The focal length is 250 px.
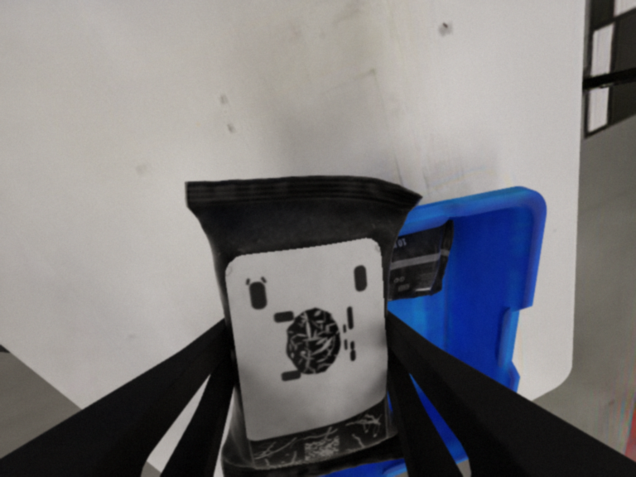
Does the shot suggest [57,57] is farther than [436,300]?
No

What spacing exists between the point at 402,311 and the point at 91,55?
0.355 metres

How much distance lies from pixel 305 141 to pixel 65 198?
193 millimetres

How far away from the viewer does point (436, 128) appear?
0.235 m

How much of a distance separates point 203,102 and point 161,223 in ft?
0.342

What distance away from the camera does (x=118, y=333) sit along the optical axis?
23.4 cm

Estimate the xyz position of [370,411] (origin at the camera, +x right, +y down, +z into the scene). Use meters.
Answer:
(0.020, 0.066, 0.094)

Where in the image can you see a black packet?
(301, 408)

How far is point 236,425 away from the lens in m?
0.099

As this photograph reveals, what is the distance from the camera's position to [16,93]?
0.542ft

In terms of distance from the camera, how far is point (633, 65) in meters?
1.112

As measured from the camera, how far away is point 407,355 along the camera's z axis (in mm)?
76

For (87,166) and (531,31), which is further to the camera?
(531,31)

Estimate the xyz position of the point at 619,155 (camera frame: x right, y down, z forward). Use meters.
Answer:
(1.542, -0.426, 1.265)

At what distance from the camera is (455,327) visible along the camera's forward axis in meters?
0.305

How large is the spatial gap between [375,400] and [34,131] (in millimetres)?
272

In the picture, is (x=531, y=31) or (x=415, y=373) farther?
(x=531, y=31)

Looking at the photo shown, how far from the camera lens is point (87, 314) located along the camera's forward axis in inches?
8.75
